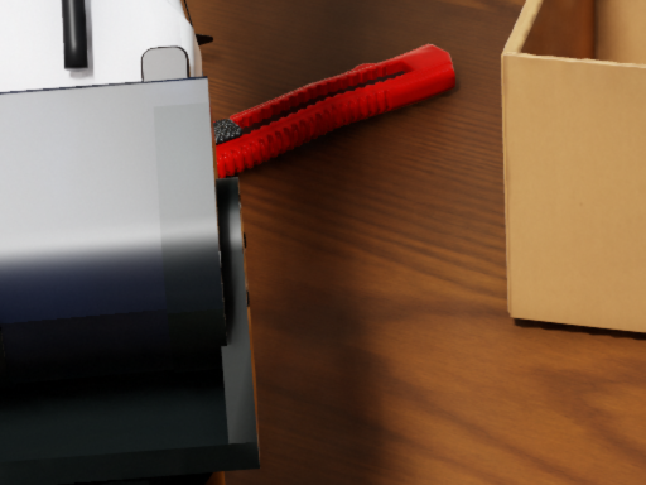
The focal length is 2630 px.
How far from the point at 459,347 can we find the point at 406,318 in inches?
0.99

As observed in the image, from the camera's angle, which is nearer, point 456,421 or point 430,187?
point 456,421

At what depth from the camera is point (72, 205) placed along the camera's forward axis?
628mm

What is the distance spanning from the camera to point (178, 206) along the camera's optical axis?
0.627m

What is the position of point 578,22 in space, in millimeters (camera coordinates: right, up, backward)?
(90, 77, -921)

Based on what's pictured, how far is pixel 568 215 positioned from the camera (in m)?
0.845

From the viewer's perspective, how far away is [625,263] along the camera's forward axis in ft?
2.785

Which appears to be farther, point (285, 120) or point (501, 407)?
point (285, 120)

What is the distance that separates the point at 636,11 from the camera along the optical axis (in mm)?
949

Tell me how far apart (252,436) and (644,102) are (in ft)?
0.751

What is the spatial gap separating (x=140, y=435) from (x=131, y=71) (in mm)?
89

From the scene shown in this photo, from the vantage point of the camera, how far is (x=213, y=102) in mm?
1015

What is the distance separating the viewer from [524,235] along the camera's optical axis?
85.4 centimetres

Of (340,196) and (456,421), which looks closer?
(456,421)

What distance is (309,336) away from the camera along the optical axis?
881 millimetres

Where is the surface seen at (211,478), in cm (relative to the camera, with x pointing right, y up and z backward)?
(-2.8, -5.8, -65.2)

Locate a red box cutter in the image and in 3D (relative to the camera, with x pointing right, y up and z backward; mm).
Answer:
(345, 106), at (8, 51, -983)
